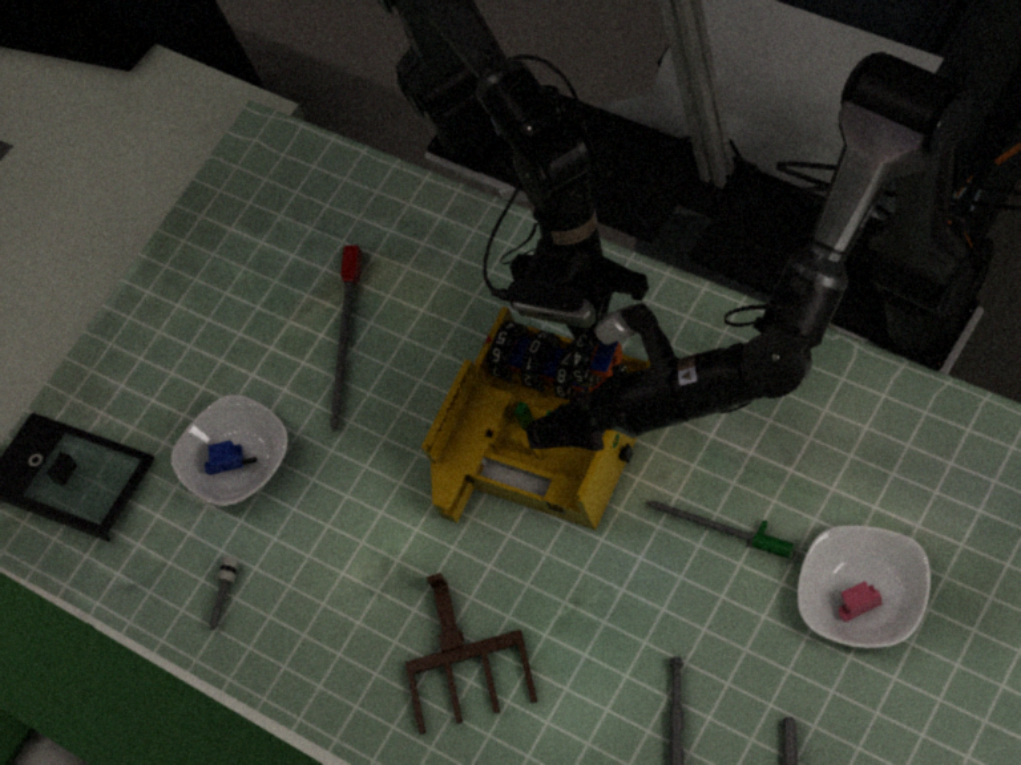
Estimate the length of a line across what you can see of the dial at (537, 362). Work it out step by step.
Physical span ≈ 6.6 cm
Edges: (527, 388), (549, 332)
Span in the image = √((549 − 527)² + (388 − 332)²) = 60 px
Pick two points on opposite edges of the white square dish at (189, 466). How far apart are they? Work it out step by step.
Physical span ≈ 12.7 cm
Edges: (190, 491), (271, 410)
Span in the image = √((271 − 190)² + (491 − 410)²) = 115 px
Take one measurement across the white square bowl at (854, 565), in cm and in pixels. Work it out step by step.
Physical span ≈ 12.8 cm
Edges: (799, 576), (929, 597)
Span in the image = √((929 − 799)² + (597 − 576)²) = 132 px
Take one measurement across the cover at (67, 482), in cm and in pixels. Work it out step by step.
Physical span ≈ 11.6 cm
Edges: (53, 520), (87, 431)
Span in the image = √((87 − 53)² + (520 − 431)²) = 95 px
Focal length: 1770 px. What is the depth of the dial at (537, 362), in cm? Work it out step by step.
Distance from the camera = focal length × physical span ÷ span in the image = 1770 × 6.6 ÷ 60 = 194.7 cm
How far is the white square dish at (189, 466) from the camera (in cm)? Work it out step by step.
Distance from the camera = focal length × physical span ÷ span in the image = 1770 × 12.7 ÷ 115 = 195.5 cm
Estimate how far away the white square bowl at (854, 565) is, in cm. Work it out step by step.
Distance from the camera = focal length × physical span ÷ span in the image = 1770 × 12.8 ÷ 132 = 171.6 cm
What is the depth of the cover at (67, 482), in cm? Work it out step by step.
Distance from the camera = focal length × physical span ÷ span in the image = 1770 × 11.6 ÷ 95 = 216.1 cm
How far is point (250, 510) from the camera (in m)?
1.987
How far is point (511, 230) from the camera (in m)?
2.082
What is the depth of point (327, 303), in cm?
209.3
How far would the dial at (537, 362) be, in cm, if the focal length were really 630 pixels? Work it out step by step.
Distance from the camera = focal length × physical span ÷ span in the image = 630 × 6.6 ÷ 60 = 69.3 cm
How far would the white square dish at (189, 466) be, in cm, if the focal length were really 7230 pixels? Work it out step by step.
Distance from the camera = focal length × physical span ÷ span in the image = 7230 × 12.7 ÷ 115 = 798.4 cm
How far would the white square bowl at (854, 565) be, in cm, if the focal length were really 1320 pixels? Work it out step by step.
Distance from the camera = focal length × physical span ÷ span in the image = 1320 × 12.8 ÷ 132 = 128.0 cm
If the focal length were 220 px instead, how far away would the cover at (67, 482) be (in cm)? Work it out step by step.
Distance from the camera = focal length × physical span ÷ span in the image = 220 × 11.6 ÷ 95 = 26.9 cm
